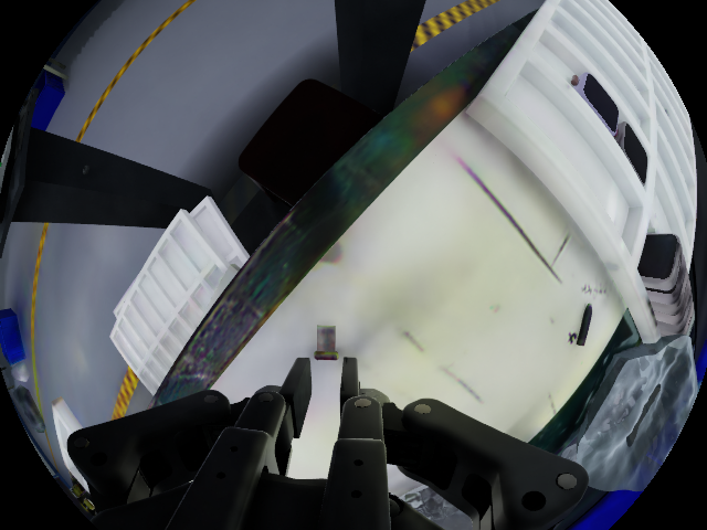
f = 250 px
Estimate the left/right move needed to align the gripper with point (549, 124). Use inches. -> 6 in to the right
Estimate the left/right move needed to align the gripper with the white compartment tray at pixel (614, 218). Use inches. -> 9 in to the right
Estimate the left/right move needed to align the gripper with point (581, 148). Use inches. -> 7 in to the right
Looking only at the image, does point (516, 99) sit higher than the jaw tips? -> yes
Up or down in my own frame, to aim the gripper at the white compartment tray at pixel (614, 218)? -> up
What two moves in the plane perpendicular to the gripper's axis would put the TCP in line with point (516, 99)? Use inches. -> 5 in to the right and 6 in up
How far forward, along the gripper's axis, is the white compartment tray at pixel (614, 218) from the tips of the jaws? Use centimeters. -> 1 cm
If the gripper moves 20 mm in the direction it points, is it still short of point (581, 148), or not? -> no
